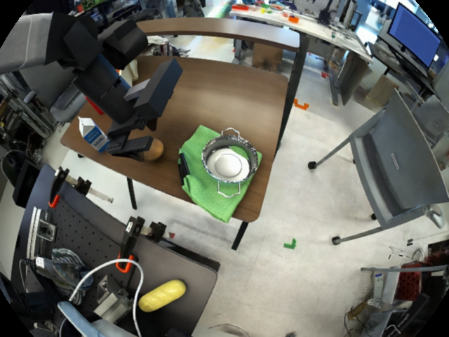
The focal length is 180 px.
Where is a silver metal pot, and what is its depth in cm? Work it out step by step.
Position in the image: (236, 168)
Edges: (208, 142), (246, 180)
Apparent size = sqrt((246 - 208)^2 + (180 - 142)^2) = 54 px
Real size ≈ 9.8 cm
Distance from the camera = focal length * real size / apparent size = 180 * 9.8 / 54 = 32.7 cm
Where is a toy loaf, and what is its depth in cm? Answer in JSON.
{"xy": [153, 296], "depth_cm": 21.9}
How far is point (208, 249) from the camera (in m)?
0.916
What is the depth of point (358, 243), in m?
0.884
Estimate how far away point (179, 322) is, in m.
0.217
